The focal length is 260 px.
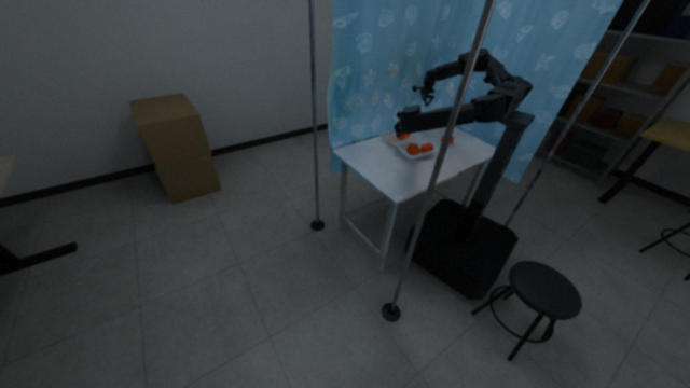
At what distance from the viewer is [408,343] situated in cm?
152.6

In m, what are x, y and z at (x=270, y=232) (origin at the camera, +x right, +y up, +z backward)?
(-0.611, -0.312, -2.137)

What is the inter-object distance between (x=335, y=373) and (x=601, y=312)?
1.781 meters

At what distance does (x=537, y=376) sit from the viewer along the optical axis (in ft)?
4.672

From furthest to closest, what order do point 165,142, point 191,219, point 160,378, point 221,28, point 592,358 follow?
point 221,28 → point 191,219 → point 165,142 → point 592,358 → point 160,378

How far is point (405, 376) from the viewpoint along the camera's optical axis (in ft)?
4.580

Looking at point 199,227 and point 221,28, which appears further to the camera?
point 221,28

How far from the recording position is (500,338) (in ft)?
5.146

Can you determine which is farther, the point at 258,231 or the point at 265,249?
the point at 258,231

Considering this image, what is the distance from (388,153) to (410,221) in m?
0.814

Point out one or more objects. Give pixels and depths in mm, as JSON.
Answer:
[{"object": "stool", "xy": [546, 280], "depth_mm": 1352}]

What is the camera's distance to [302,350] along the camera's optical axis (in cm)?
147.0

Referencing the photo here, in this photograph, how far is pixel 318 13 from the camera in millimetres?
2768

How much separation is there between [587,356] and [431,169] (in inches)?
54.88

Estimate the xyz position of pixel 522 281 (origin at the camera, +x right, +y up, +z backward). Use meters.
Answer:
(0.909, -0.450, -1.343)

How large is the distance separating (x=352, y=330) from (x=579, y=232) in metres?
2.198

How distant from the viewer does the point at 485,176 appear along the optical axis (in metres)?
1.514

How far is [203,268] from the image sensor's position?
6.054ft
